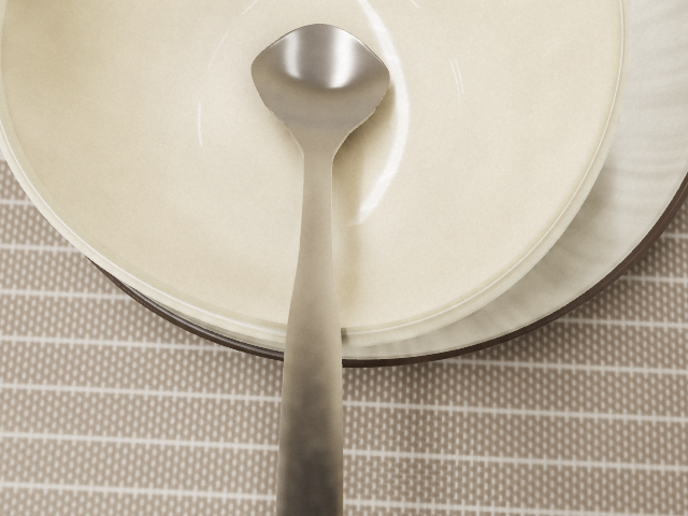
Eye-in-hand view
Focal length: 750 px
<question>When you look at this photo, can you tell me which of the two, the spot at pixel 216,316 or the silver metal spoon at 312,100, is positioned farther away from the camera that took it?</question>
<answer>Seen from the camera, of the spot at pixel 216,316 and the silver metal spoon at 312,100 the further one is the silver metal spoon at 312,100.</answer>
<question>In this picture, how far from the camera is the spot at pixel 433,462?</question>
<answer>Along the camera's viewing axis, the spot at pixel 433,462 is 19.8cm out.</answer>
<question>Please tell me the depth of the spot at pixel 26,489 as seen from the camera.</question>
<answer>The image puts the spot at pixel 26,489 at a depth of 19.9cm.</answer>
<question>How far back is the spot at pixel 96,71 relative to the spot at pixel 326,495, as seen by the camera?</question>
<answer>From the viewpoint, the spot at pixel 96,71 is farther than the spot at pixel 326,495 by approximately 7.2cm.</answer>
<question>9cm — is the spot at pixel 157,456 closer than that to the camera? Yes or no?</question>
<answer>no</answer>
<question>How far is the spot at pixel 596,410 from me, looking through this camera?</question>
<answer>In camera coordinates, the spot at pixel 596,410 has a depth of 19.9cm.</answer>
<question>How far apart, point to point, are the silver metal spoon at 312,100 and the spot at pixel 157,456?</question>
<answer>Measured in 3D, the distance from the silver metal spoon at 312,100 to the spot at pixel 157,456 is 10.1cm.</answer>
